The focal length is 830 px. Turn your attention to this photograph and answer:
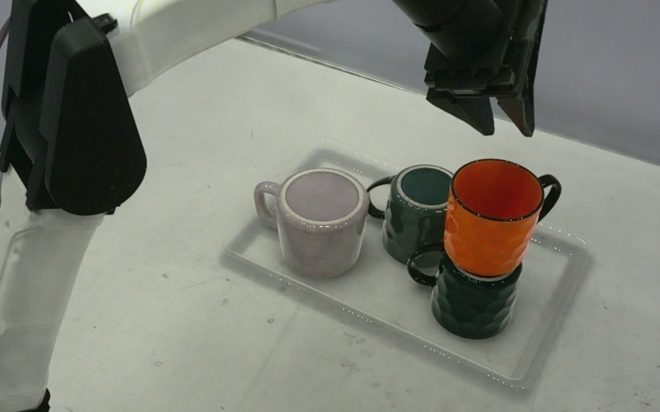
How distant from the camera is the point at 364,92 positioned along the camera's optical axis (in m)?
1.213

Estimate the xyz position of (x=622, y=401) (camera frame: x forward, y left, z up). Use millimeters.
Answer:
(849, -298, -199)

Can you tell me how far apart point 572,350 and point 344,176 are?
0.312m

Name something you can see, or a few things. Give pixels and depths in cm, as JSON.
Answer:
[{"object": "orange mug", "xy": [489, 208], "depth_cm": 88.1}, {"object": "light mauve mug", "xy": [325, 225], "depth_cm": 88.9}]

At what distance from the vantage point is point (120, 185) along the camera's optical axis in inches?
20.98

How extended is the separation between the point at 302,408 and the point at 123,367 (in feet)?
0.623

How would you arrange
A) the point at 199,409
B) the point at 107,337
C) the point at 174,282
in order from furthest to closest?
the point at 174,282 > the point at 107,337 > the point at 199,409

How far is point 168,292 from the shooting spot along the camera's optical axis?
0.931 meters

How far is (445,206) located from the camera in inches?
36.00

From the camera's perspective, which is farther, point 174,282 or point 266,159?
point 266,159

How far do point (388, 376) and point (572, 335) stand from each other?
8.35 inches

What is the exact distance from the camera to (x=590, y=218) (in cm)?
104.0

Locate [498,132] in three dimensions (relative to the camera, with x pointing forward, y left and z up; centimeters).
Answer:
(115.7, -23.3, 10.2)

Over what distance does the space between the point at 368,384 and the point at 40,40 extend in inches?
19.21

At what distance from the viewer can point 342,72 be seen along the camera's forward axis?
124.7cm

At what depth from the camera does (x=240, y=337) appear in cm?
88.9

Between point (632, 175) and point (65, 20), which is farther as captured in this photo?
point (632, 175)

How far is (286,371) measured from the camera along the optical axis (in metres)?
0.860
